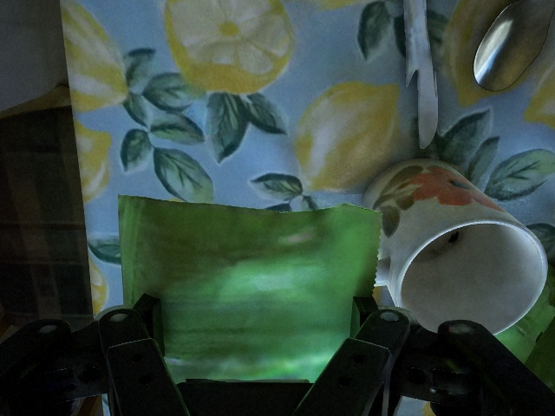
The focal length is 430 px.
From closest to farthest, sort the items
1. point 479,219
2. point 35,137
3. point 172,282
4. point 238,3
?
1. point 172,282
2. point 479,219
3. point 238,3
4. point 35,137

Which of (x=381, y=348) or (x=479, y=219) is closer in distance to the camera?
(x=381, y=348)

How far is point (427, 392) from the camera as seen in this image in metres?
0.12

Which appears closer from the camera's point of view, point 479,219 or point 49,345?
point 49,345

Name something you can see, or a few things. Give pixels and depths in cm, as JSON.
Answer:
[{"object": "white plastic knife", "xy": [416, 16], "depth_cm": 26.7}, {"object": "silver spoon", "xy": [493, 66], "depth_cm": 27.2}]

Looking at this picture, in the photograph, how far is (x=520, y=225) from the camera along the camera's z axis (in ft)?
0.73

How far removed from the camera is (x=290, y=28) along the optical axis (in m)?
0.27

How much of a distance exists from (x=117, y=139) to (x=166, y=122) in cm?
3.7

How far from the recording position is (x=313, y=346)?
15.2 cm

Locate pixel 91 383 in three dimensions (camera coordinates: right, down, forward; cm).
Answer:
(-5.3, 5.0, 12.3)

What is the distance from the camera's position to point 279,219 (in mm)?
145

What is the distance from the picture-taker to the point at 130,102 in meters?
0.29

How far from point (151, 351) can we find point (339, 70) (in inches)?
9.05

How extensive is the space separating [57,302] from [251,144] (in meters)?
0.57

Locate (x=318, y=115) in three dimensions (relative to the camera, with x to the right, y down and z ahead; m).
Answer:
(0.028, -0.063, 0.294)

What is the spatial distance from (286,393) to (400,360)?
0.04 m

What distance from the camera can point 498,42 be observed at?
27.1 centimetres

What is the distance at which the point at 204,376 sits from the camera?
0.15 meters
